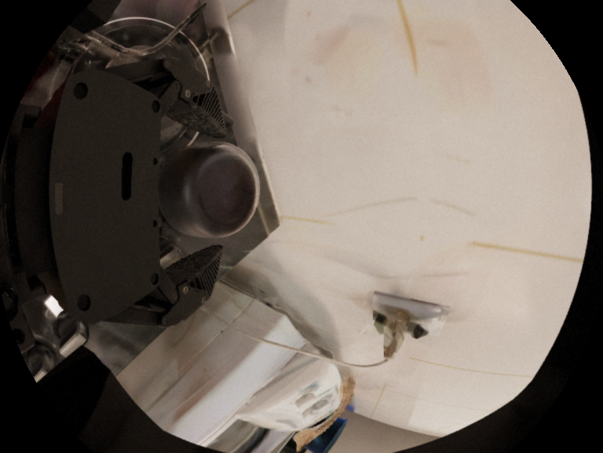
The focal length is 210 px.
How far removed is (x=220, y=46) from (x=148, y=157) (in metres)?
0.260

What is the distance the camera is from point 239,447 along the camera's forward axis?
454 mm

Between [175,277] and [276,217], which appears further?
[276,217]

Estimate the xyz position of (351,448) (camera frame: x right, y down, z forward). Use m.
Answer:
(0.366, 1.630, 0.910)

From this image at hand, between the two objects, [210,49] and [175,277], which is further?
[210,49]

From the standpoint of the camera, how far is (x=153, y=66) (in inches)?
2.53

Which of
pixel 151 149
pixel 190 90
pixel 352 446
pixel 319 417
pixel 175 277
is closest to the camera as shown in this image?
pixel 151 149

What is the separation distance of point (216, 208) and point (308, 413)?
52.9cm

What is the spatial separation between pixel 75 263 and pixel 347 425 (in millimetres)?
1895

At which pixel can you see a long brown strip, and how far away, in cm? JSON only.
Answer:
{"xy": [302, 439], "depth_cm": 47.0}

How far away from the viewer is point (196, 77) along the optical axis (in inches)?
3.79

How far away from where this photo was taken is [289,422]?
1.284 feet

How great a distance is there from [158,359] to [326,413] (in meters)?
0.550

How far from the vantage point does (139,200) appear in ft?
0.200

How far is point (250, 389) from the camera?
0.322 metres

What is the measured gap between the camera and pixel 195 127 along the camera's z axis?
137mm

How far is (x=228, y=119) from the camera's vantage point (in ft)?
0.598

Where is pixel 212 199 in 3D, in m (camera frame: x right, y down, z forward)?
(-0.075, -0.023, 0.167)
